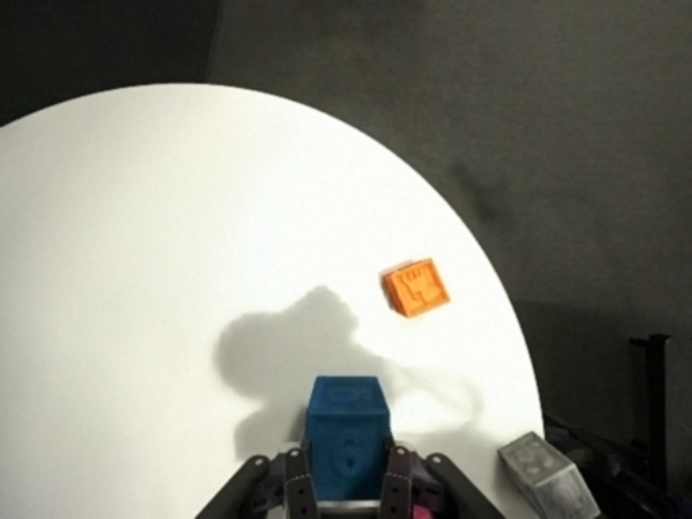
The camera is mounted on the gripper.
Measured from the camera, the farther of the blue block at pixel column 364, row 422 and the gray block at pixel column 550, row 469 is the gray block.
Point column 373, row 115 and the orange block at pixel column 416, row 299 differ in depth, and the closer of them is the orange block at pixel column 416, row 299.
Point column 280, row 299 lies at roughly 30.1 cm from the camera.
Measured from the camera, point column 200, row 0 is 104.9 cm away.
